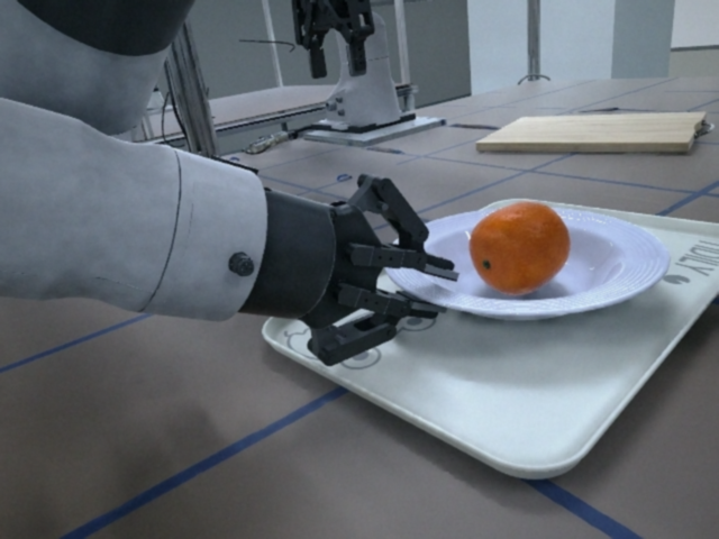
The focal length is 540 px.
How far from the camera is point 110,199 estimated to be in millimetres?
233

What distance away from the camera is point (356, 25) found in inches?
24.90

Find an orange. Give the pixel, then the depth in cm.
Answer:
(498, 244), 40.6 cm

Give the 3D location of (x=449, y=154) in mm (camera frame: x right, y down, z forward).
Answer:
(165, -211, 980)

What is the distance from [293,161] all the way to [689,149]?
0.702 m

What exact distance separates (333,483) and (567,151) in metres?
0.748

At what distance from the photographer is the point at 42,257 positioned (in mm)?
221

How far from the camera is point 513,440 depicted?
29.6 cm

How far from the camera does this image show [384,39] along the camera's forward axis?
1197 mm

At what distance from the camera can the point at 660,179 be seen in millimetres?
693

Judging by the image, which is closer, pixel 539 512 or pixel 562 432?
pixel 539 512

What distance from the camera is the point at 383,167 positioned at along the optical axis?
37.45 inches

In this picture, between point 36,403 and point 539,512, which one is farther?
point 36,403

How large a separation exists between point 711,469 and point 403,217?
0.711 feet

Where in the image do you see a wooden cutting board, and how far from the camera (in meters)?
(553, 134), 0.938 meters

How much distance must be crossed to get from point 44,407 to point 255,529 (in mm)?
222

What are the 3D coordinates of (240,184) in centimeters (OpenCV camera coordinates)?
(-6.1, -4.4, 27.5)

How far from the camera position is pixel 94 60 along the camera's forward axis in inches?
9.84

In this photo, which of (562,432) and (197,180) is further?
(562,432)
